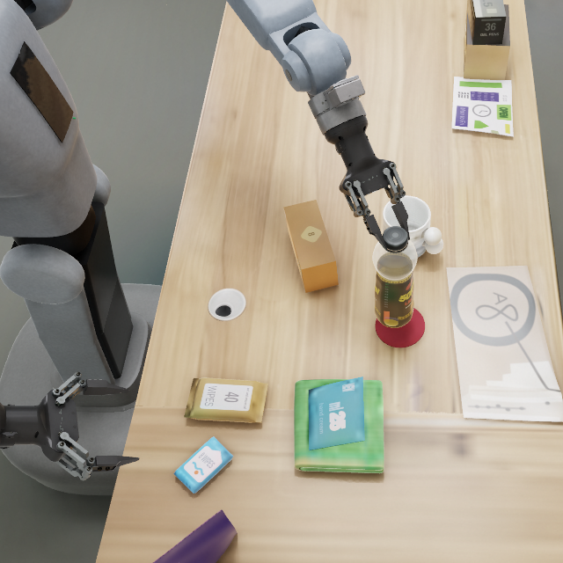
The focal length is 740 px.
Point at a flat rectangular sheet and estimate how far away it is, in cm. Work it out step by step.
Location: (500, 333)
Opposite edges: (455, 350), (546, 340)
Apparent span = sqrt((546 - 455)^2 + (350 - 340)^2) = 92 px
Physical span: about 16.6 cm
Distance = focal length * physical span / apparent span = 740 * 16.6 / 92 = 133.5 cm
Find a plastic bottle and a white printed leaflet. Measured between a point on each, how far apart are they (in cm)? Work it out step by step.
Plastic bottle: at (396, 292), depth: about 122.4 cm
White printed leaflet: at (476, 98), depth: about 169.0 cm
Offset in the image plane: about 47.6 cm
Depth offset = 169.0 - 122.4 = 46.6 cm
Distance = sqrt(offset in the image plane^2 + depth offset^2) = sqrt(47.6^2 + 46.6^2) = 66.6 cm
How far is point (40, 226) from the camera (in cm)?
127.4
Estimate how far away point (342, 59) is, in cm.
110.0
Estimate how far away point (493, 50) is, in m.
1.655
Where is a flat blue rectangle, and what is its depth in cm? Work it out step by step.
Location: (339, 420)
Opposite edges: (335, 382), (337, 445)
Apparent span = sqrt((337 - 335)^2 + (445 - 382)^2) = 63 px
Physical span: about 11.2 cm
Distance = focal length * physical span / apparent span = 740 * 11.2 / 63 = 131.6 cm
